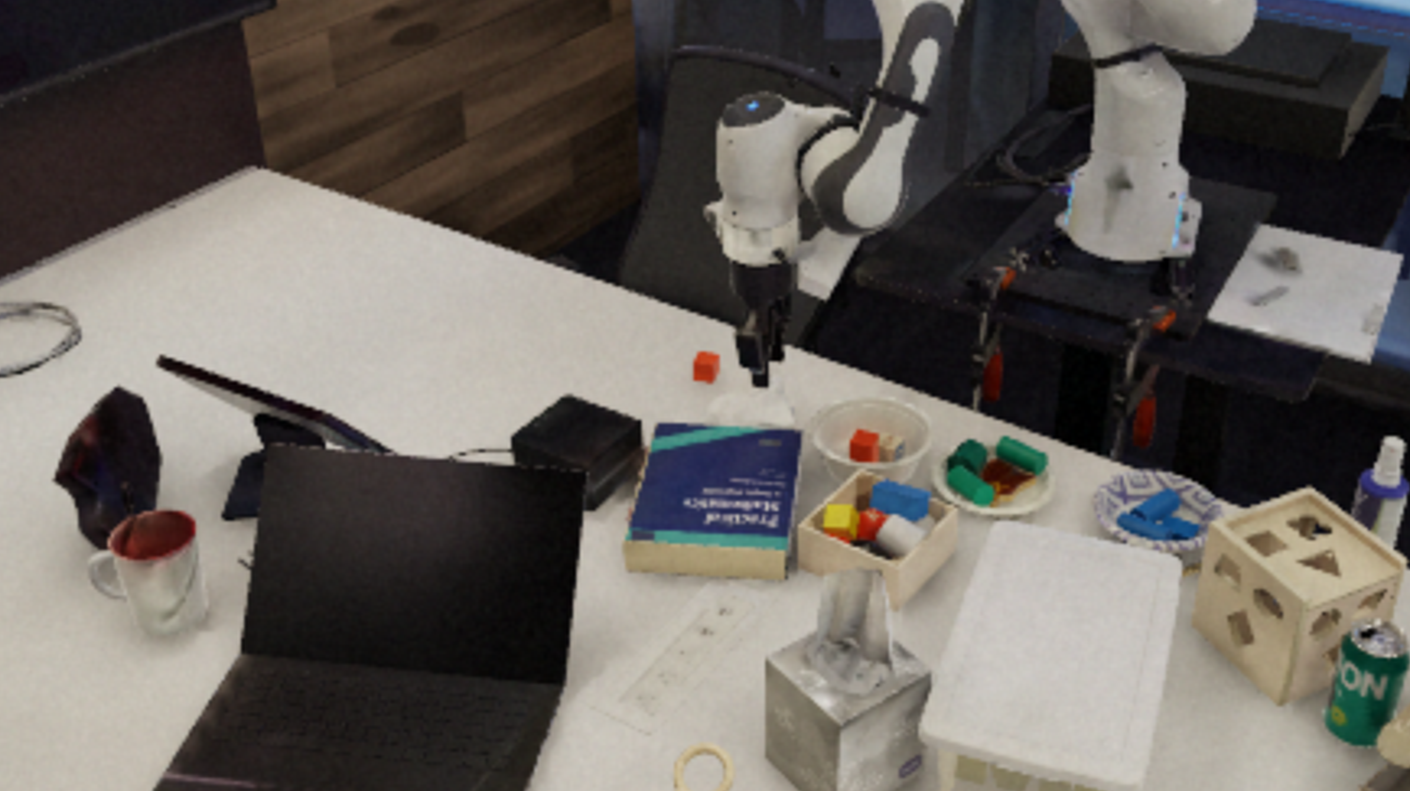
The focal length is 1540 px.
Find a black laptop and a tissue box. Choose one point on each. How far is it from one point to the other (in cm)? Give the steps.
Black laptop: at (402, 734), depth ≈ 150.1 cm
Tissue box: at (841, 737), depth ≈ 137.3 cm
Gap in the image plane ≈ 42.5 cm
Depth gap = 150.1 - 137.3 = 12.8 cm
Distance = √(gap in the image plane² + depth gap²) = √(42.5² + 12.8²) = 44.4 cm
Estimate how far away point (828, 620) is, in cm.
142.8
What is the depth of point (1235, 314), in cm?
195.5
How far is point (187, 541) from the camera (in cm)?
160.1
